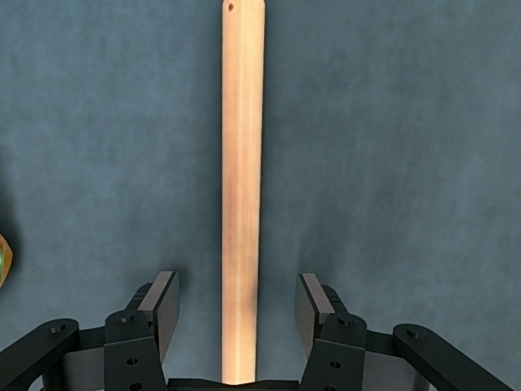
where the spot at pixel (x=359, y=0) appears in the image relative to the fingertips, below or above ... above
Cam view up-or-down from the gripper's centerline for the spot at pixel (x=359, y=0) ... up
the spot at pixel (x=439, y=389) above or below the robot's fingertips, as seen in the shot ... below
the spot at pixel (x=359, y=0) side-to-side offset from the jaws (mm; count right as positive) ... 45
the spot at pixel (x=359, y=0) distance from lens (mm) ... 135
